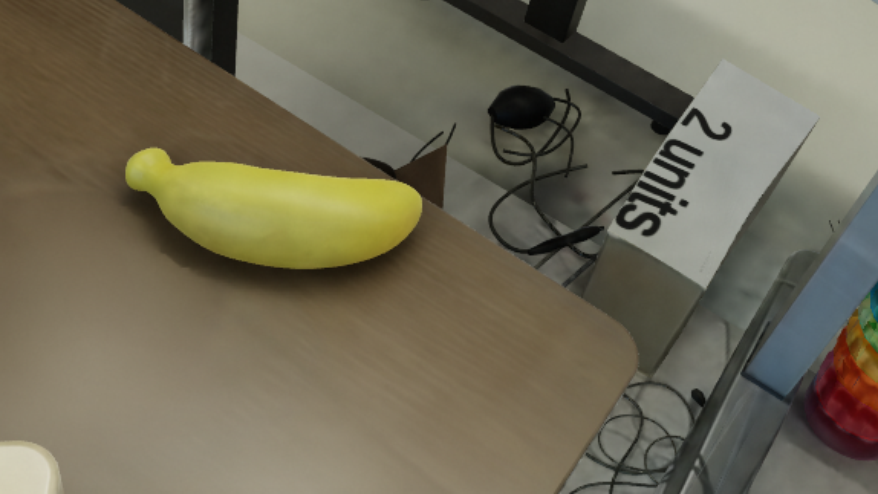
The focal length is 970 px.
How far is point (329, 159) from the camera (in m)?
0.37
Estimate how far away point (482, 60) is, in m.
1.55
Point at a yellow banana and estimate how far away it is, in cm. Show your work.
Pixel: (231, 208)
Opposite edges: (156, 199), (408, 233)
Size in pixels = √((408 - 156)² + (233 - 199)²) = 254 px
Actual size ≈ 8.1 cm
Depth = focal length · actual size / size in pixels = 970 · 8.1 / 254 = 30.9 cm
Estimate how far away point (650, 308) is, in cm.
113.0
